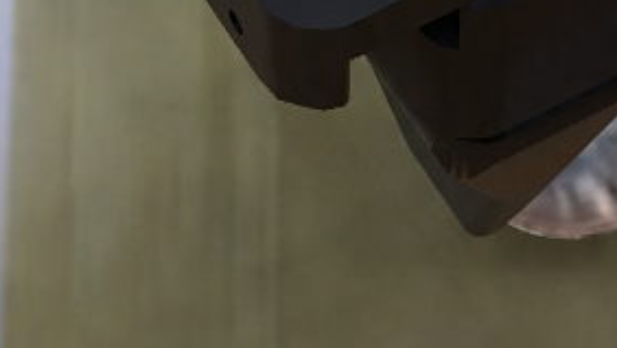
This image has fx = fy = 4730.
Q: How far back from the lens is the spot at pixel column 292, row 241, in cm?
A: About 52.6 cm
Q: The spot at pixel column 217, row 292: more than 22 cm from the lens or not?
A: Yes
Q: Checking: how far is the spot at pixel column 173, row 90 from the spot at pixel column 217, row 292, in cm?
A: About 2.7 cm
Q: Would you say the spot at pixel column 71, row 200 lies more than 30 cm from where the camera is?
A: Yes
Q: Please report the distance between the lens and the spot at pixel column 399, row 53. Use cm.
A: About 41.6 cm
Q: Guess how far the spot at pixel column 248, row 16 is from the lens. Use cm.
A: About 39.9 cm
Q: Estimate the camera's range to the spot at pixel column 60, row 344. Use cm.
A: About 51.9 cm
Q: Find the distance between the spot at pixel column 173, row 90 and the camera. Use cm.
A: About 53.7 cm
